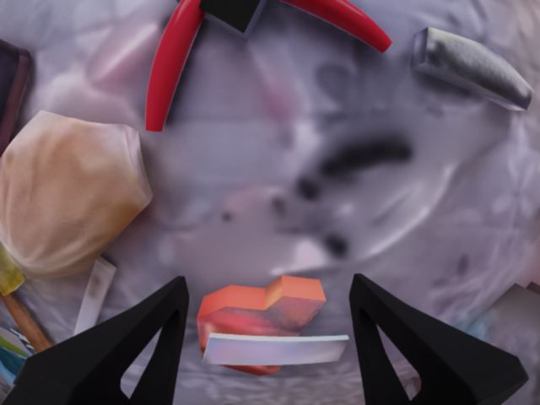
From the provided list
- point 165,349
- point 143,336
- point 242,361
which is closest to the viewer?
point 143,336

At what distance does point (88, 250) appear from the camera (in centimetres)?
9.8

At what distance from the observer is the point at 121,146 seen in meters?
0.087

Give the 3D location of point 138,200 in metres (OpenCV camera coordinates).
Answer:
(-0.050, -0.001, 0.096)

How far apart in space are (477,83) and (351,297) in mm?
109

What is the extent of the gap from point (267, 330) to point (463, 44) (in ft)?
0.494

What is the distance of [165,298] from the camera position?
0.087 m

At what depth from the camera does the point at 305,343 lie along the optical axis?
0.110 m

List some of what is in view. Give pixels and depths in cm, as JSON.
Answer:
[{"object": "small grey block", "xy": [460, 63], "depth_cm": 8.4}, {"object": "long wooden stick", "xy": [35, 338], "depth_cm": 12.6}, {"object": "red handled pliers", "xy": [159, 86], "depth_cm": 8.7}]

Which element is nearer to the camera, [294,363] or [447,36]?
[447,36]

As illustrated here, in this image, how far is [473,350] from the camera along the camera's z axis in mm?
45

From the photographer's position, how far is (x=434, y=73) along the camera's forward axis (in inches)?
3.70

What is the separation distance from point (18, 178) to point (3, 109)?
50 mm

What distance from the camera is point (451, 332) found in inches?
2.15

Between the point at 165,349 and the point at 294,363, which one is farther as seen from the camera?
the point at 294,363

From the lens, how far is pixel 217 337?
105 mm

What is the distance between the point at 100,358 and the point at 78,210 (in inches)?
2.44

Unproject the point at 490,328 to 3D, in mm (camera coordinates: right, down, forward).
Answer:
(141, 80, 121)
